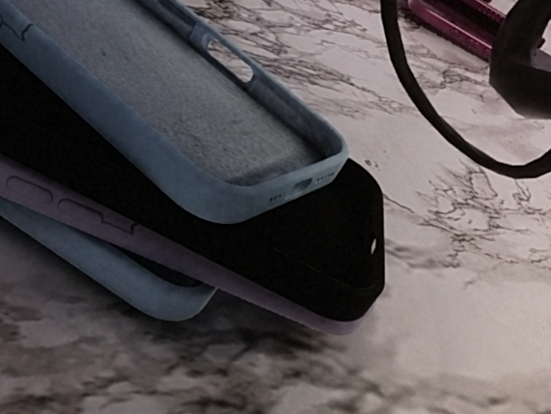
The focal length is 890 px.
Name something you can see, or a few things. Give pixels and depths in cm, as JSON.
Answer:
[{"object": "light blue phone case", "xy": [258, 149], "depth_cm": 25.7}]

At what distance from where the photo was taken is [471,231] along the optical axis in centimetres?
38.1

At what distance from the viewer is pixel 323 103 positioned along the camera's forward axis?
1.351 feet

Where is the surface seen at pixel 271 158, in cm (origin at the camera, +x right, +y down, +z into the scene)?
(-0.1, -1.4, 25.7)

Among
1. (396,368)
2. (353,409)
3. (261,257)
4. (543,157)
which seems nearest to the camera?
(543,157)

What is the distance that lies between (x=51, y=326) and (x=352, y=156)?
0.629ft

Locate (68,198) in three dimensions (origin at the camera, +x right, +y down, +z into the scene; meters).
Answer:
(-0.052, -0.002, 0.223)

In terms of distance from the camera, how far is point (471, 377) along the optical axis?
29.4 centimetres

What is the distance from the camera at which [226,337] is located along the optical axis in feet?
0.818

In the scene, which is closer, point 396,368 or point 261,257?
point 261,257

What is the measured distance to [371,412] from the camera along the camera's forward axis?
255mm

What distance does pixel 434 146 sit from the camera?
0.437m

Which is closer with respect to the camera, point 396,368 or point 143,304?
point 143,304

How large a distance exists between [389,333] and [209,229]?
0.095m

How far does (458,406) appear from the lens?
27.8 centimetres

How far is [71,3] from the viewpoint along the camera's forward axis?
0.272m

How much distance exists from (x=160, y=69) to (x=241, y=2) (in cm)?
20.9

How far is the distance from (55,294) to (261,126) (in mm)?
82
